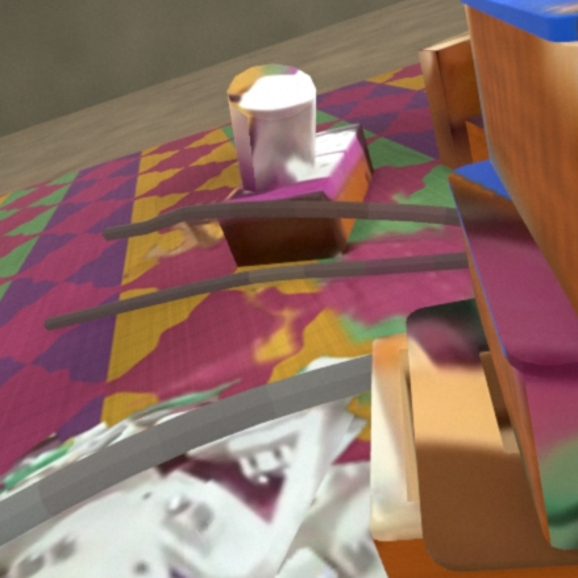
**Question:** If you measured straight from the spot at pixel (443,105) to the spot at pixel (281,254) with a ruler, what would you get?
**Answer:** 14.3 centimetres

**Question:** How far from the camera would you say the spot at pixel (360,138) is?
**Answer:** 36.9 centimetres

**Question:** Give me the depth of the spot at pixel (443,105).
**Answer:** 32.6 centimetres

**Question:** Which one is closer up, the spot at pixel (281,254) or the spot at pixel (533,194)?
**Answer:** The spot at pixel (533,194)

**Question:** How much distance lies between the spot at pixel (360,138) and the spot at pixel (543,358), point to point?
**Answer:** 32.2 centimetres

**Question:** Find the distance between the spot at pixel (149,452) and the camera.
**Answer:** 17.3 centimetres

